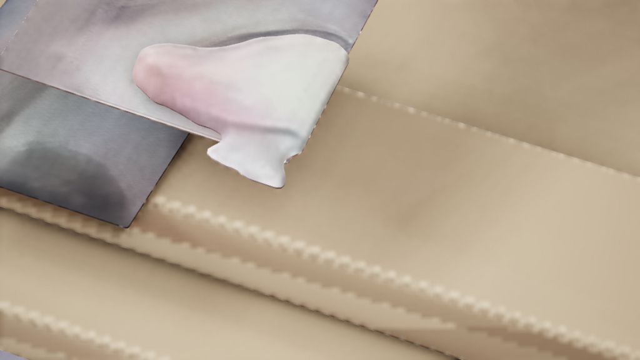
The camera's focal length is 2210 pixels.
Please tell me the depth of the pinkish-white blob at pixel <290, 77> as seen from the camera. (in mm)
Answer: 715 millimetres
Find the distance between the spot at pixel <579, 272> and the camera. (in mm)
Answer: 723 millimetres
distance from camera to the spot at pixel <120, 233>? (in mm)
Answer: 758 millimetres
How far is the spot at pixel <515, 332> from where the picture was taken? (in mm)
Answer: 712 millimetres
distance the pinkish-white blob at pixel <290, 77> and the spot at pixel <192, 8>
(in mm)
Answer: 48 millimetres
